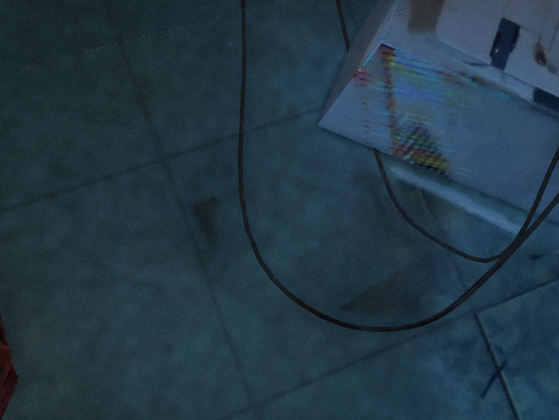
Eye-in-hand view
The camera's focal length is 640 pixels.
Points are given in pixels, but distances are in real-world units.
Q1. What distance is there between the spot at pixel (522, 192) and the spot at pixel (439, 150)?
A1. Going straight from the spot at pixel (522, 192) to the spot at pixel (439, 150) covers 0.144 metres.

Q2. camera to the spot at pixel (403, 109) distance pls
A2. The distance from the camera to the spot at pixel (403, 109) is 0.777 metres.

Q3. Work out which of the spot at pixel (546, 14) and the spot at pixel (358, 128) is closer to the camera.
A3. Between the spot at pixel (546, 14) and the spot at pixel (358, 128), the one more in the foreground is the spot at pixel (546, 14).

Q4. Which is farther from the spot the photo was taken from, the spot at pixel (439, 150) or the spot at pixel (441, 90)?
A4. Ranking the spot at pixel (439, 150) and the spot at pixel (441, 90) by depth, the farther comes out as the spot at pixel (439, 150).

